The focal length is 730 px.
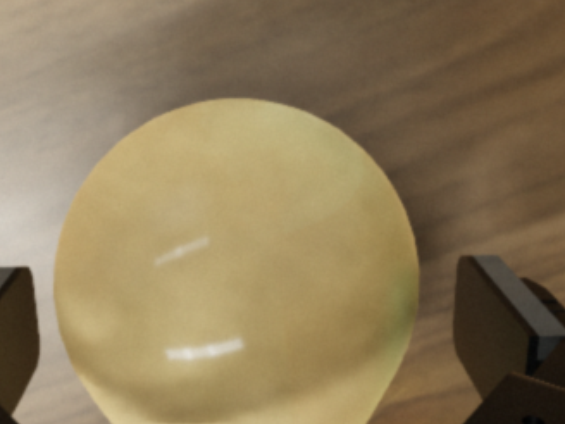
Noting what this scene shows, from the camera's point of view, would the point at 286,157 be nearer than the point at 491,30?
Yes

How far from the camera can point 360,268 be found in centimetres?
11.6

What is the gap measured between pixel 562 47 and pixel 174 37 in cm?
8.8

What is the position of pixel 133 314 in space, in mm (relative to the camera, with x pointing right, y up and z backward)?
(-23, -16, -112)

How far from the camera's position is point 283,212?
11.2cm

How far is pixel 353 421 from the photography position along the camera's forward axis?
12.9 centimetres

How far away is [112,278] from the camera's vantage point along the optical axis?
0.114 meters

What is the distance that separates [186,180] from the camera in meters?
0.114

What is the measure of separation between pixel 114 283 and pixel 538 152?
0.109 metres

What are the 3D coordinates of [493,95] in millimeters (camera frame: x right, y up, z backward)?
(49, 27, -169)

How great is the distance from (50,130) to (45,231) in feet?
0.084

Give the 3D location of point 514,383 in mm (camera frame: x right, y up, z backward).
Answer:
(28, -20, -88)

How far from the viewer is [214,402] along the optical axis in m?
0.113

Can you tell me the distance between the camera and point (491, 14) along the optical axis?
0.163m

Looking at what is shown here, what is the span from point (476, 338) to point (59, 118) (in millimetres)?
104

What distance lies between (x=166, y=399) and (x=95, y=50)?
0.085 m

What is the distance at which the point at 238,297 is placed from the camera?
0.109 metres

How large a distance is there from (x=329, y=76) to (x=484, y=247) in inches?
2.27

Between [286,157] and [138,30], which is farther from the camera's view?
[138,30]

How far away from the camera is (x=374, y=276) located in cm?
11.8
